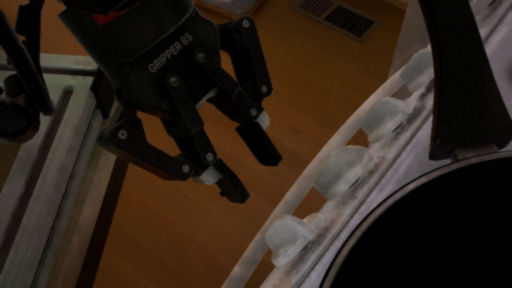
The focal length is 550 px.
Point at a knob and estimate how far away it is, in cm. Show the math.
Location: (382, 110)
Opposite edges: (373, 103), (398, 127)
Size in the image = sqrt((398 - 373)**2 + (127 - 103)**2) = 35 px
Real size ~ 3.0 cm
Depth = focal length * real size / size in the image = 550 * 3.0 / 35 = 47.1 cm
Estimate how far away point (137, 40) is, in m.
0.32
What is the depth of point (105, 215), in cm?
48.7
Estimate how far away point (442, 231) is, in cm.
29.0
